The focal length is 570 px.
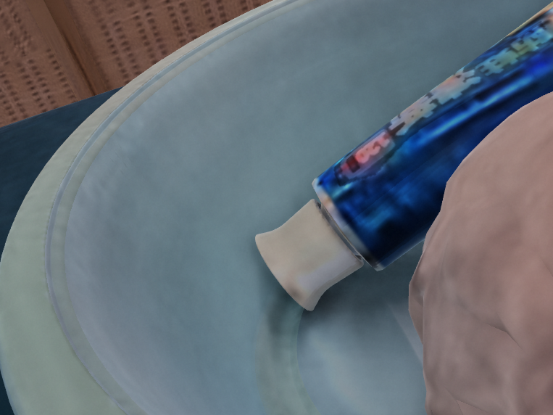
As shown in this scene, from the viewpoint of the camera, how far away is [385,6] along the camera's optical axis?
236mm

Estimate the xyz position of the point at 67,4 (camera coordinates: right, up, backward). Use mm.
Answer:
(-375, 364, -1020)

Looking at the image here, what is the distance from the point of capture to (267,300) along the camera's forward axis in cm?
20.3

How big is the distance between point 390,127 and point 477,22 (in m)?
0.094

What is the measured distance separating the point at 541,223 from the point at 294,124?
0.487 feet

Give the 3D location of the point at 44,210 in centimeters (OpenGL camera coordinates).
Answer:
(-5.3, -0.1, -12.9)

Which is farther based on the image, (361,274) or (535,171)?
(361,274)

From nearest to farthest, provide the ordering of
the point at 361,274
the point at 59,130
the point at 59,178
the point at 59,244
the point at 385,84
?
the point at 59,244
the point at 59,178
the point at 361,274
the point at 385,84
the point at 59,130

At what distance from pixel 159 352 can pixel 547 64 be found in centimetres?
13.3

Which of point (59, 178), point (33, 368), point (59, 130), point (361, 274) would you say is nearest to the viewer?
point (33, 368)

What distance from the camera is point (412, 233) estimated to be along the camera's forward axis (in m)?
0.174

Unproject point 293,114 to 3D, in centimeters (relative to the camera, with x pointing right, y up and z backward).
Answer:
(0.7, 3.8, -23.2)

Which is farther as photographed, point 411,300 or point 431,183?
point 431,183

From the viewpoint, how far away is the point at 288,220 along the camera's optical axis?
0.189 metres

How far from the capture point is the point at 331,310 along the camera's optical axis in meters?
0.193

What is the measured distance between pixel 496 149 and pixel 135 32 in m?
1.034

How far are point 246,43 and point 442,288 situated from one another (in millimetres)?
140

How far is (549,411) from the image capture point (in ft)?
0.275

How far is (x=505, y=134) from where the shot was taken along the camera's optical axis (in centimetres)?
11.8

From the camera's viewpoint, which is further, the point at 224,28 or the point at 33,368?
the point at 224,28

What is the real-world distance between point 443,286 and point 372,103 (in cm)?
15.0

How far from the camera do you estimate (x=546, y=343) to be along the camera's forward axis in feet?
0.281

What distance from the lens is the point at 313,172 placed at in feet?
0.773
